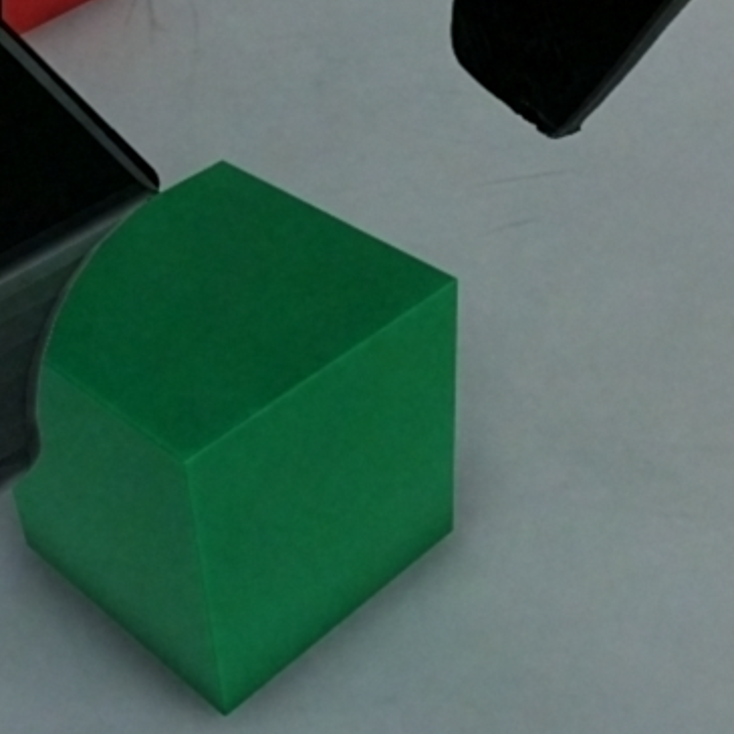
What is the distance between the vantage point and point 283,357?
0.170 meters

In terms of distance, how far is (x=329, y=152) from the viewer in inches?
12.12

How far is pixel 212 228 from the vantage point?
194 millimetres

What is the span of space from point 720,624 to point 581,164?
132 mm

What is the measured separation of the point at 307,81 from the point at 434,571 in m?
0.167

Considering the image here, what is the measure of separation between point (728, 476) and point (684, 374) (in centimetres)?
2.7

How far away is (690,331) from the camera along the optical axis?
0.827 ft

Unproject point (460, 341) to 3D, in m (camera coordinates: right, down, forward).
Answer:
(0.018, -0.005, 0.252)

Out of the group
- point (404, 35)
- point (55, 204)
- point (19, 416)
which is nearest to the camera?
point (55, 204)

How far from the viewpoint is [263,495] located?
0.170 meters

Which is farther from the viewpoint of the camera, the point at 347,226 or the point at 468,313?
the point at 468,313

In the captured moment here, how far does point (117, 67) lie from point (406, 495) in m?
0.191

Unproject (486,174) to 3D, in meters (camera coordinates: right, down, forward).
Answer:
(0.027, -0.043, 0.298)

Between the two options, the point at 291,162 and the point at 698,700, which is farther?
the point at 291,162

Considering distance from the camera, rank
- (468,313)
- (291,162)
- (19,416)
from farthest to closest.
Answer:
(291,162) → (468,313) → (19,416)

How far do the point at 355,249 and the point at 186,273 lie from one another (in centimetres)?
2.4

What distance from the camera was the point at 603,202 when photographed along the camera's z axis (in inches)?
11.32

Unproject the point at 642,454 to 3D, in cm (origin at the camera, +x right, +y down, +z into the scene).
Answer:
(4.7, 1.5, 22.7)

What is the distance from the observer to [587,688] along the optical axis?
190mm

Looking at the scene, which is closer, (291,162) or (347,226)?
(347,226)

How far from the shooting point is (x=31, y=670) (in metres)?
0.194

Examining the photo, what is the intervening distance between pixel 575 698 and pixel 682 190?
138mm

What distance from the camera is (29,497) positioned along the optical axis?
201mm
